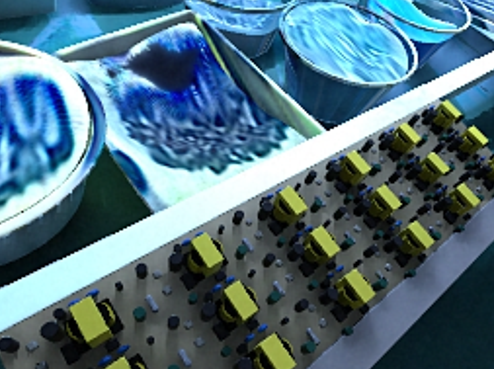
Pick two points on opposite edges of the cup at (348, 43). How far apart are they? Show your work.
Real size: about 14.4 cm
Edges: (288, 13), (405, 72)
Size in pixels = sqrt((405 - 288)^2 + (72 - 13)^2) = 131 px
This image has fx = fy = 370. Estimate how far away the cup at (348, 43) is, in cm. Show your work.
Distance from the camera = focal length * real size / size in pixels = 370 * 14.4 / 131 = 40.7 cm
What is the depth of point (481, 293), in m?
0.338
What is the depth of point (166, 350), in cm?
19.9
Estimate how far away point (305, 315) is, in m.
0.230
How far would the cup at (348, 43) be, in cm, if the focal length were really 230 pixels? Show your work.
Distance from the camera = focal length * real size / size in pixels = 230 * 14.4 / 131 = 25.3 cm
